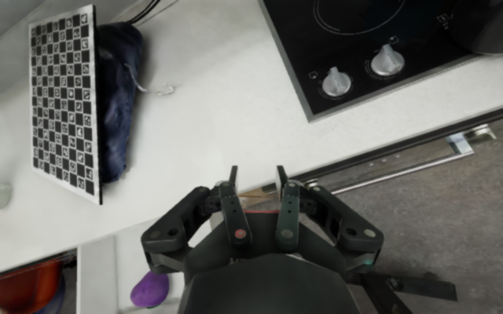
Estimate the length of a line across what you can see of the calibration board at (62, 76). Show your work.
Real size: about 41.0 cm
Opposite edges: (59, 14), (68, 189)
Apparent size = sqrt((68 - 59)^2 + (189 - 14)^2) = 175 px
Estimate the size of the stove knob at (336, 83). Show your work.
Real size: about 4.2 cm
Opposite edges: (330, 95), (343, 73)
Apparent size = sqrt((343 - 330)^2 + (95 - 73)^2) = 26 px
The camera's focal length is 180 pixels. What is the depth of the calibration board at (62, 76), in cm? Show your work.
Distance from the camera = focal length * real size / apparent size = 180 * 41.0 / 175 = 42.2 cm
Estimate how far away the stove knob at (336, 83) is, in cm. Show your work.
Distance from the camera = focal length * real size / apparent size = 180 * 4.2 / 26 = 29.1 cm
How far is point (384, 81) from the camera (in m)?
0.274
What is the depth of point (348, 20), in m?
0.312
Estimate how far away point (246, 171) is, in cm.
31.5
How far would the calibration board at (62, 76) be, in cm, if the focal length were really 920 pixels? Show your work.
Distance from the camera = focal length * real size / apparent size = 920 * 41.0 / 175 = 215.5 cm
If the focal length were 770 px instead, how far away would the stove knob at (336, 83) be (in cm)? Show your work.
Distance from the camera = focal length * real size / apparent size = 770 * 4.2 / 26 = 124.4 cm
